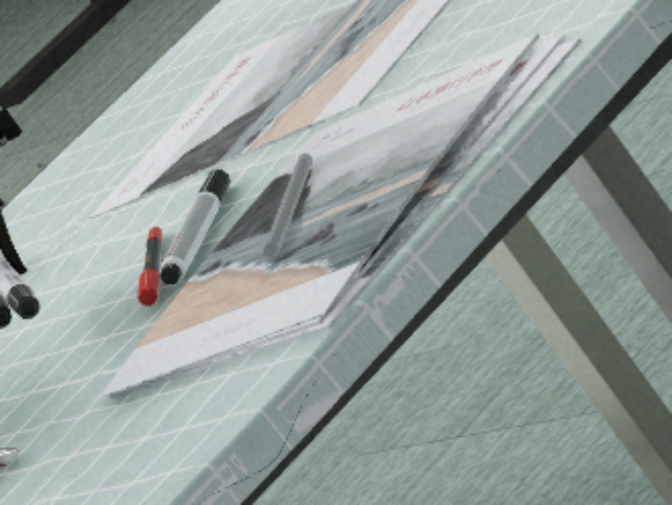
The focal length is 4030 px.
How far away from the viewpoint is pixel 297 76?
2761 mm

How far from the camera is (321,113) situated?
263.2 cm

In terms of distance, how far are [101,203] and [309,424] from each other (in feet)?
2.14

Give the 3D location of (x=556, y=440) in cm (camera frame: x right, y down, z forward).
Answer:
(22.7, 19.4, 417.6)

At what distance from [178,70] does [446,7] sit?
40.2 cm

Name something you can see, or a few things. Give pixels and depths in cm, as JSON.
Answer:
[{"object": "brochure", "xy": [274, 111], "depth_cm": 271.8}]

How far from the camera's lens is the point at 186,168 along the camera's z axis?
2738 millimetres

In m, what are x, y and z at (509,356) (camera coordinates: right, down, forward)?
(0.193, 0.116, 4.491)

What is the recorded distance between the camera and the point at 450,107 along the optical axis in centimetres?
241.1

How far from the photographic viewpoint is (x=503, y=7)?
258.1cm

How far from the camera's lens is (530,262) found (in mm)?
3717

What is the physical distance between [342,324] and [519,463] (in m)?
1.98

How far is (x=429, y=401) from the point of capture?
4.53 metres

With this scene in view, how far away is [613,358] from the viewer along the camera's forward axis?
3755 millimetres
